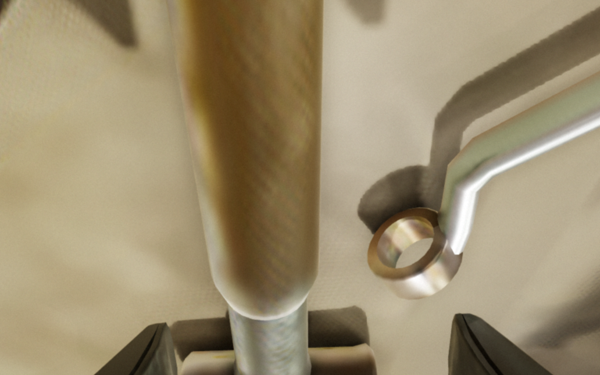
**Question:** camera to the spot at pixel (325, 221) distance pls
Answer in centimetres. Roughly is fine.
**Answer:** 16

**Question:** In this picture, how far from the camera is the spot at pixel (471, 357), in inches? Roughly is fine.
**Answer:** 3

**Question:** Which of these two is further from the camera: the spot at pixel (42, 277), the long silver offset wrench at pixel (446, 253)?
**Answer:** spot at pixel (42, 277)

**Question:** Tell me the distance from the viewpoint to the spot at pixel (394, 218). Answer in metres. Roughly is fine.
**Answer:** 0.16

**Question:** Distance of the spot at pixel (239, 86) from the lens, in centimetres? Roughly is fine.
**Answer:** 10

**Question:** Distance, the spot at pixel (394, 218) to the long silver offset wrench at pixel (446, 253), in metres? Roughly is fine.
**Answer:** 0.02

